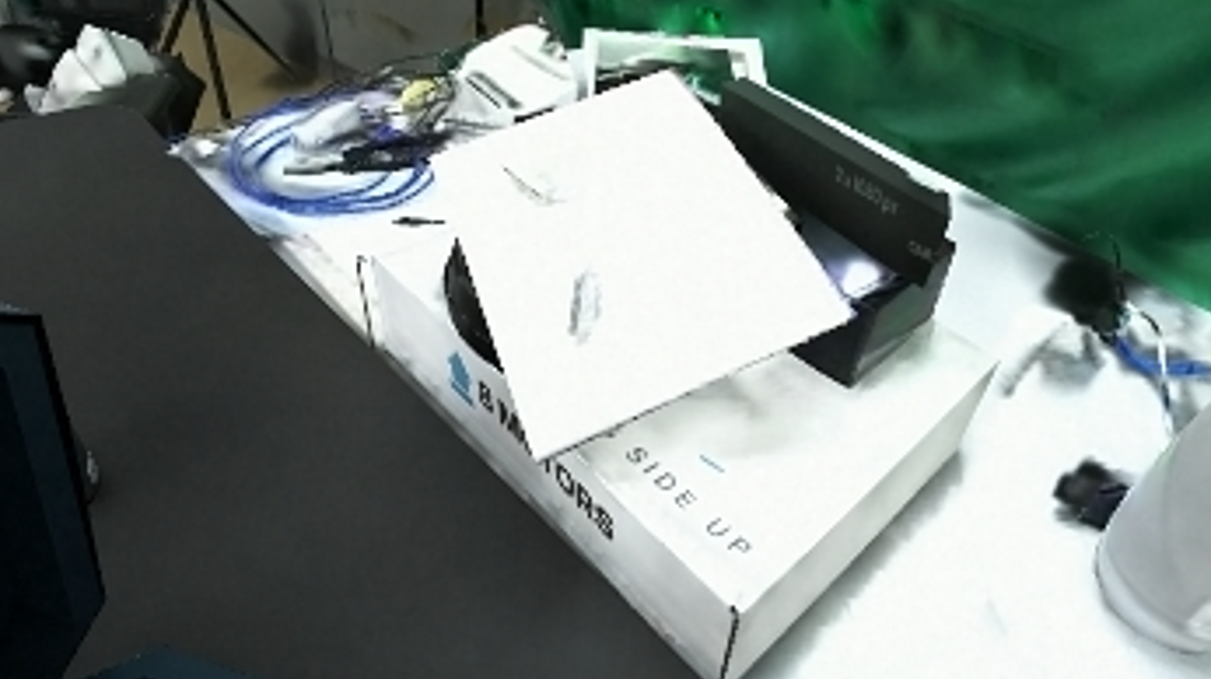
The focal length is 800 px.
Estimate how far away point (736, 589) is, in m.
0.456
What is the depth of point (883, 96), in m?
1.246
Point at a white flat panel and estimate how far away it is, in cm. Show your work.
Location: (589, 218)
Edge pixels: (483, 311), (759, 183)
Size in the image = sqrt((759 - 483)^2 + (311 - 183)^2) = 304 px
Real size: about 21.3 cm
Distance = focal length * real size / size in the image = 800 * 21.3 / 304 = 56.1 cm
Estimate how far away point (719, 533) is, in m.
0.484
